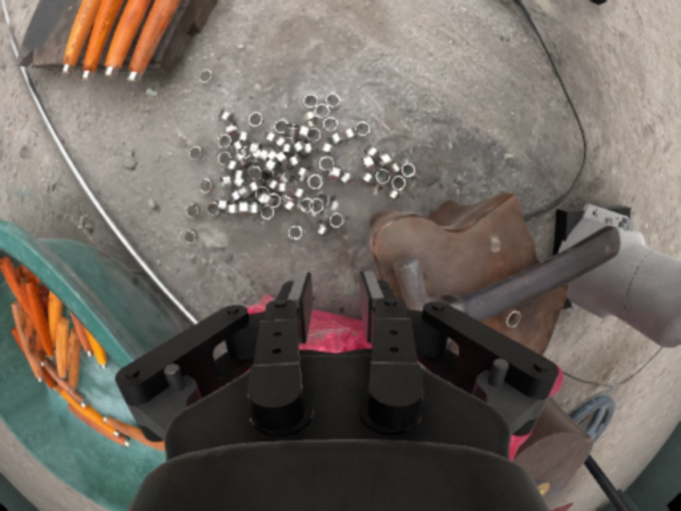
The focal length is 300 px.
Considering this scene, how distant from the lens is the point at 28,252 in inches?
7.16

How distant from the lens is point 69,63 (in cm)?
20.4

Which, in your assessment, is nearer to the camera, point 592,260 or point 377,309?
point 377,309

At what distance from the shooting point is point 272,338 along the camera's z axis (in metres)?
0.08

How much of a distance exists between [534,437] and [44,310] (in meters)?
0.90

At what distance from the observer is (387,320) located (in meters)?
0.09

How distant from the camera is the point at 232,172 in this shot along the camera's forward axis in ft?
1.10

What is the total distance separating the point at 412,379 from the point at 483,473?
0.121 ft

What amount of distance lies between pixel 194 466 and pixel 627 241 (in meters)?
0.49

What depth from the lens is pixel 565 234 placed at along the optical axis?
368 mm

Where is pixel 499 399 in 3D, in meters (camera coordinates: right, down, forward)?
(0.045, 0.041, 0.069)

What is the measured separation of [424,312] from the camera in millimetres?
109

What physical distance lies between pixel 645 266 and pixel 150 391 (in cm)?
46.7

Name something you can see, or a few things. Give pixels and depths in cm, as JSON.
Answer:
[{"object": "finished handle", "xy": [65, 386], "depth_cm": 39.3}, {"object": "wooden rod", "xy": [32, 353], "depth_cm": 33.5}]

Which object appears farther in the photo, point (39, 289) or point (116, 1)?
point (39, 289)

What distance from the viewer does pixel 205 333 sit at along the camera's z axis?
93mm

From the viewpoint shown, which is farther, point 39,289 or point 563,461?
point 563,461

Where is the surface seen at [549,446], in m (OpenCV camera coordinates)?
(0.378, 0.345, 0.366)
